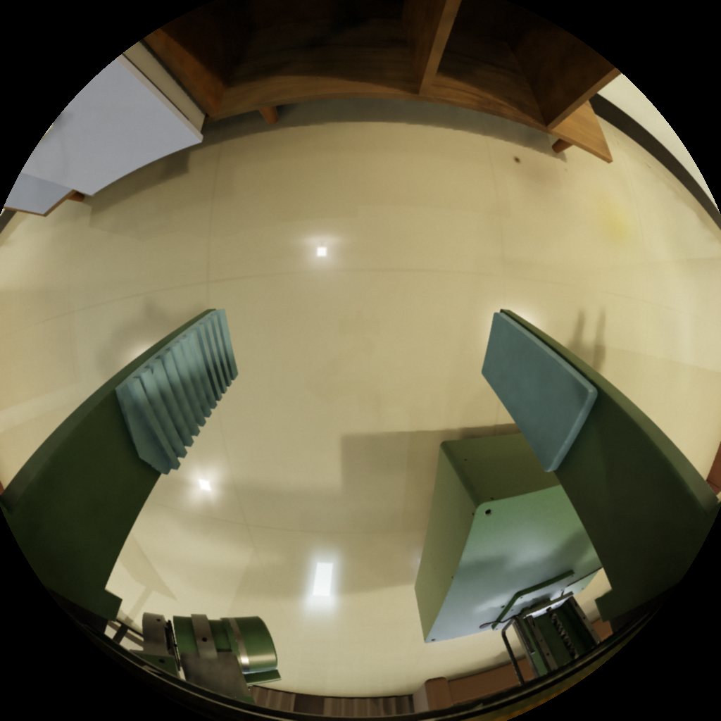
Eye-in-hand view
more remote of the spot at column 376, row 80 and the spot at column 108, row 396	spot at column 376, row 80
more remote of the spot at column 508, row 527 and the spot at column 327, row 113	spot at column 327, row 113
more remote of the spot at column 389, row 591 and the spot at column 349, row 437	spot at column 389, row 591
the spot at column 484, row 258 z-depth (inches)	18.5
